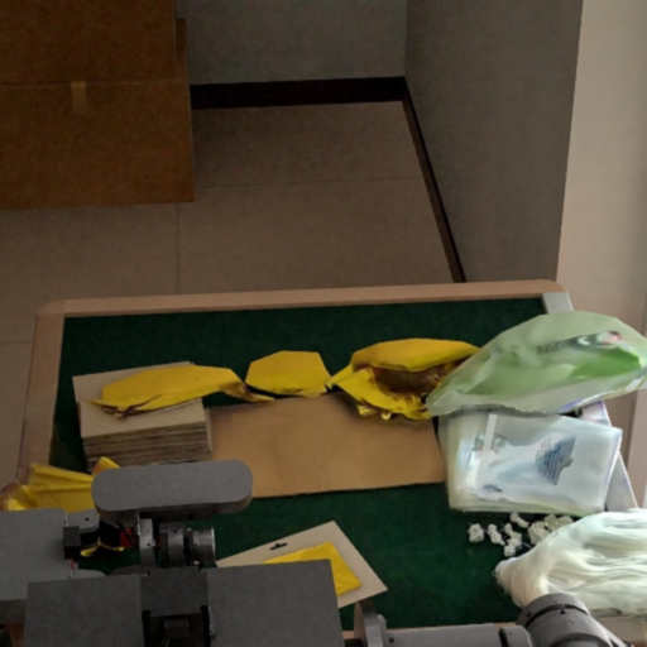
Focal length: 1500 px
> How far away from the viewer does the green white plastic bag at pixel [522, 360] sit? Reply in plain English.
243 cm from the camera.
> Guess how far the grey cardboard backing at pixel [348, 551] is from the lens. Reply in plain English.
That's 219 cm.
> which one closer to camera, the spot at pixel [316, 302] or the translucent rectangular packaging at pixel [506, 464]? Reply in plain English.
Closer: the translucent rectangular packaging at pixel [506, 464]
